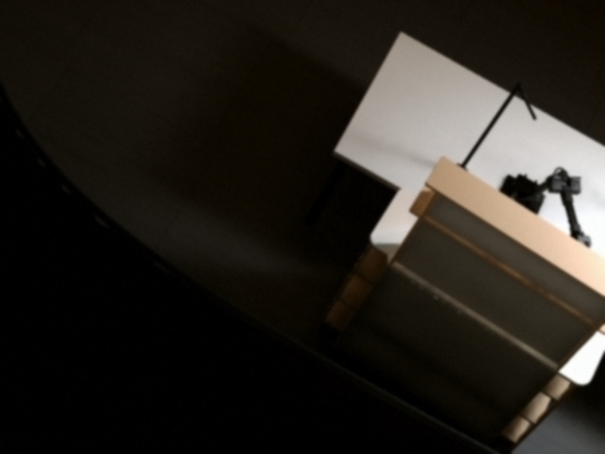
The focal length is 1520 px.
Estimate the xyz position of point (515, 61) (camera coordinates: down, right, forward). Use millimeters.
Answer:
(-662, 856, 6123)

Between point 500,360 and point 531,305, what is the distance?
0.919 feet

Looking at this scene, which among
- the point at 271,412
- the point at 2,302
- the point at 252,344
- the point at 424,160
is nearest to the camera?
the point at 252,344

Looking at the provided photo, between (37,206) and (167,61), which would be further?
(167,61)

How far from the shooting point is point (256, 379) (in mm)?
4032

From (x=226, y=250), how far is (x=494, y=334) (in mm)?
1032

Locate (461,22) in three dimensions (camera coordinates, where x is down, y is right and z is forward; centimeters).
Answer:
(-82.6, 64.3, 615.0)

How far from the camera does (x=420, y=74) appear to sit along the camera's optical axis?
5298 millimetres

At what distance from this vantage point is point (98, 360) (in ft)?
14.266

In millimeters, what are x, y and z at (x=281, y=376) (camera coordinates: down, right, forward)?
(387, -55, 3940)

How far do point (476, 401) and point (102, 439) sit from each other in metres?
1.212

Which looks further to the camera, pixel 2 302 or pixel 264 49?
pixel 264 49

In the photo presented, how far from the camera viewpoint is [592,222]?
5173 mm

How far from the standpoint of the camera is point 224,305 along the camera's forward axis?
383.0 centimetres

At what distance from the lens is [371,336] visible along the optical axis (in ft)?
16.235

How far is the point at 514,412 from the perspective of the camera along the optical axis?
487.5 cm

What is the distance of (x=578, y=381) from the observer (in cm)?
464.7

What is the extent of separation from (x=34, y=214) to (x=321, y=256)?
1457 millimetres

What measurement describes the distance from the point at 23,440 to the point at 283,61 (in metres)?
1.870

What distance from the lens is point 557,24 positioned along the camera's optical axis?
20.733 ft

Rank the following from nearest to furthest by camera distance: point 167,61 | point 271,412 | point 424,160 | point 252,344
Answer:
point 252,344
point 271,412
point 424,160
point 167,61

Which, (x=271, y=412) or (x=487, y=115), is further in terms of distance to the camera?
(x=487, y=115)

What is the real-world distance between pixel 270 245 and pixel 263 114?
56.3 centimetres
